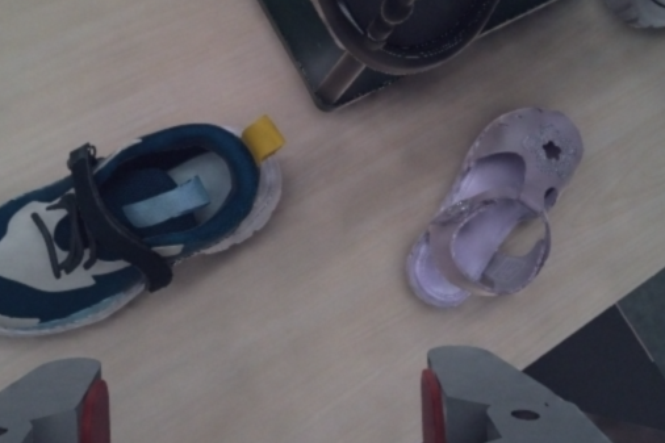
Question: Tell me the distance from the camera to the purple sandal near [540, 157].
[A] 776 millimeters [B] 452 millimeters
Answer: B

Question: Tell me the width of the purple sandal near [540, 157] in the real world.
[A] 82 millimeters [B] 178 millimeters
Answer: A

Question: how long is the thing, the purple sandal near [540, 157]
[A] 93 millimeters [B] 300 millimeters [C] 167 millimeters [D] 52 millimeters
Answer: C

